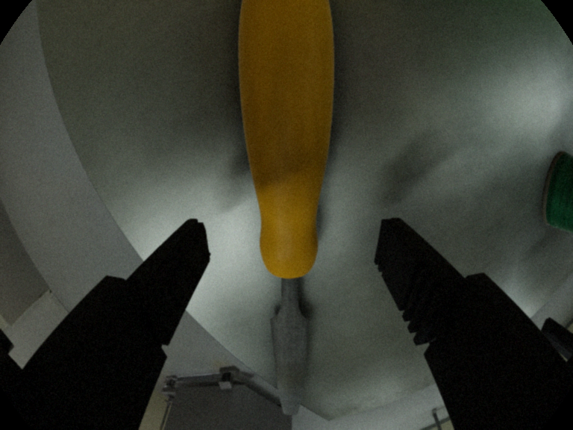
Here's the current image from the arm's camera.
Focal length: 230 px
> Please tell me the depth of the point at (268, 359) as seen from the camera.
A) 13.1 cm
B) 22.1 cm
C) 4.6 cm
D) 7.8 cm
A
> What's the distance to the point at (524, 158) from the camera position?
A) 15.2 cm
B) 7.8 cm
C) 29.6 cm
D) 4.0 cm
B
> Could you estimate how much farther the point at (223, 408) is from the camera than the point at (139, 245)?
A) 220.9 cm
B) 102.5 cm
C) 1026.2 cm
D) 476.1 cm
B
> depth from camera for the point at (260, 413)
A) 62.0 cm
B) 131.8 cm
B
> The point at (174, 158) — depth?
A) 8.3 cm
B) 4.0 cm
A
> What distance separates the point at (287, 179) from the camera?
A) 9.4 cm
B) 6.5 cm
B
